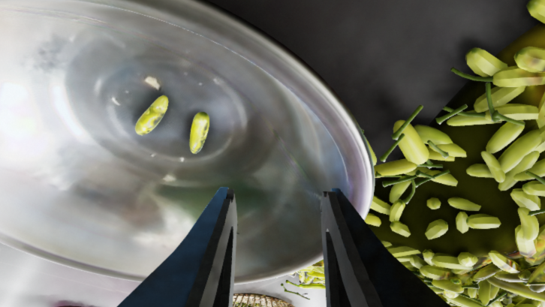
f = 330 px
Measure how much further back the spot at pixel 261,278 is relative to the spot at pixel 526,230. Measure in m. A rough figure will do.
=> about 0.06 m
Guess how far the spot at pixel 306,221 is from the lens. Measure in m. A rough figure will do.
=> about 0.25 m
Distance of the spot at pixel 2,90 from the lens in m? A rough figure will do.
=> about 0.20 m
